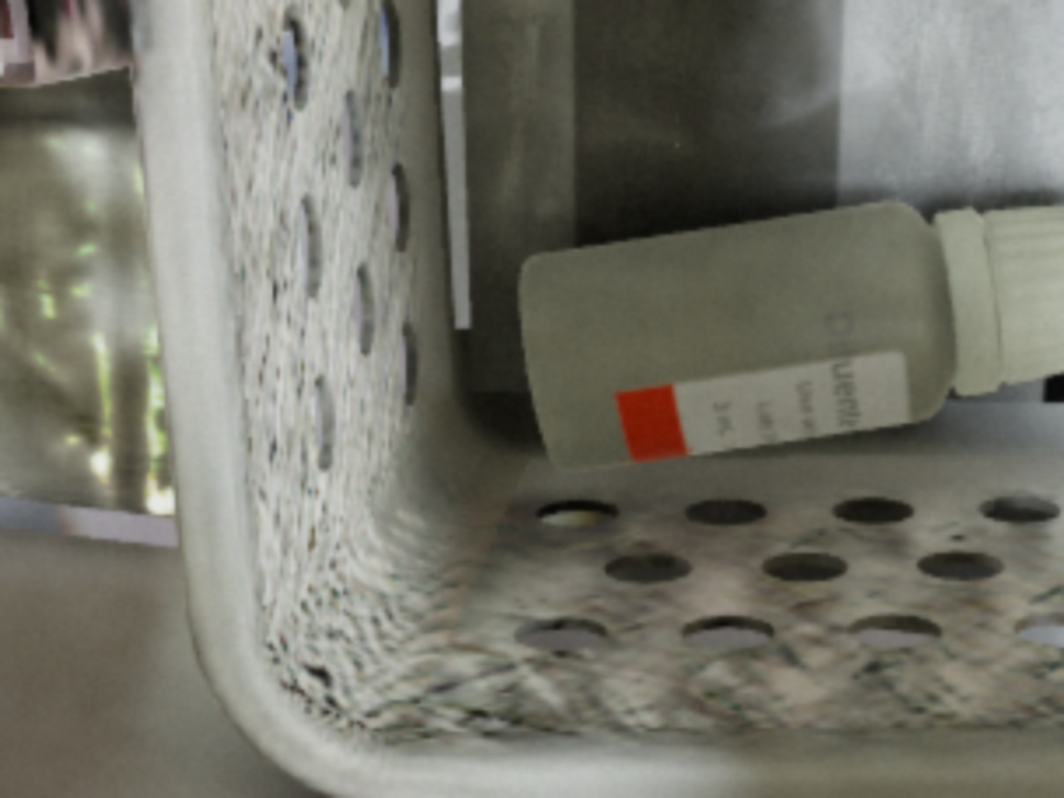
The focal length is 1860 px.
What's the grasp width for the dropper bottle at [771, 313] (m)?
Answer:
0.022
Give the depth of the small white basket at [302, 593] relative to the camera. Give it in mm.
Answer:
171
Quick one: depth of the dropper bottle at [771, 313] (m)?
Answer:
0.187
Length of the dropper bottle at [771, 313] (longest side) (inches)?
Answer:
1.7
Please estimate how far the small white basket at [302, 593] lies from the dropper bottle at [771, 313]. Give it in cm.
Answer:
5.4
